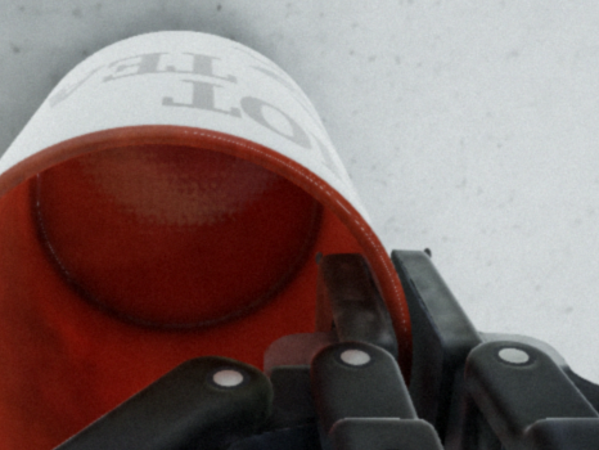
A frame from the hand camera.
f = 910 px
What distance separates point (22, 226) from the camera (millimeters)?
213 millimeters
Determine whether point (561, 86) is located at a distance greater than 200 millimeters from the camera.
yes
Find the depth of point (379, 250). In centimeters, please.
14.3 centimeters
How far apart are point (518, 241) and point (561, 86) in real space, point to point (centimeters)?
4.4 centimeters
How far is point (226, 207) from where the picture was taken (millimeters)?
229 millimeters
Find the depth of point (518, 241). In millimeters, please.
268 millimeters
